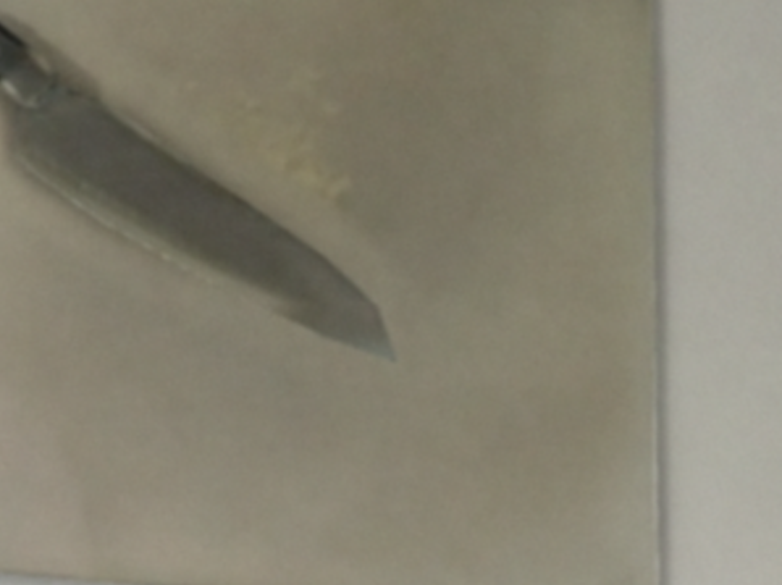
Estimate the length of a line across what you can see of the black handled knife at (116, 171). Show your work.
Physical size ≈ 5.0 cm
Edges: (88, 212), (146, 130)
Size in the image = sqrt((146 - 88)^2 + (212 - 130)^2) = 100 px
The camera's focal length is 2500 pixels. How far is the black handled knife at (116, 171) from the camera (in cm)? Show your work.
Distance = focal length * physical size / size in the image = 2500 * 5.0 / 100 = 125.0 cm
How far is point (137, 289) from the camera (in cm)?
119.0
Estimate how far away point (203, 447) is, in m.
1.152
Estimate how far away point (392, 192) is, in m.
1.213
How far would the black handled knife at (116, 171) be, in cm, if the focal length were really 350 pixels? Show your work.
Distance = focal length * physical size / size in the image = 350 * 5.0 / 100 = 17.5 cm
